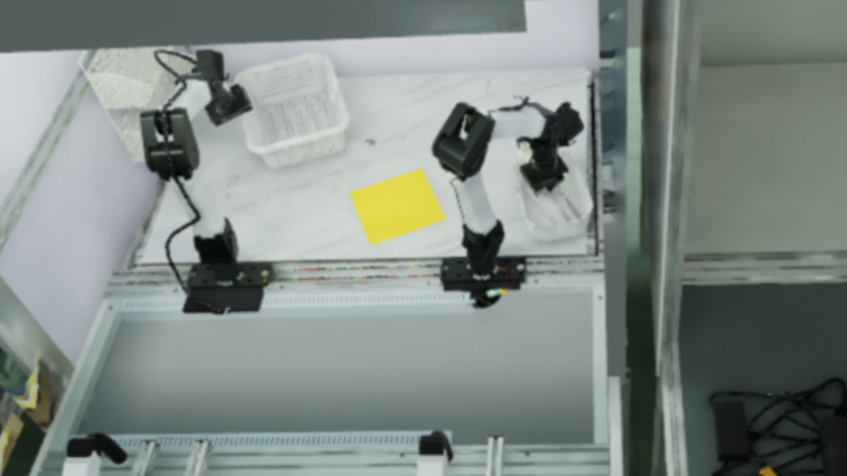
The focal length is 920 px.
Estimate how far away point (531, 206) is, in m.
2.297
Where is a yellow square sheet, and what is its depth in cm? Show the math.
Location: (385, 199)
Edges: (360, 219), (433, 192)
Size in the image = √((433 - 360)² + (219 - 192)²) = 78 px
True size ≈ 19.6 cm
Depth = focal length · true size / size in the image = 920 · 19.6 / 78 = 231.2 cm
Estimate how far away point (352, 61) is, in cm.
267.8
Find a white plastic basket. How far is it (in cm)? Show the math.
Location: (254, 131)
Edges: (243, 123), (342, 97)
Size in the image = √((342 - 243)² + (123 - 97)²) = 102 px
True size ≈ 26.6 cm
Depth = focal length · true size / size in the image = 920 · 26.6 / 102 = 239.9 cm
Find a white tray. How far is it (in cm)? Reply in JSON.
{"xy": [572, 182], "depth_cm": 233.8}
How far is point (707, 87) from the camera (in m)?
2.540
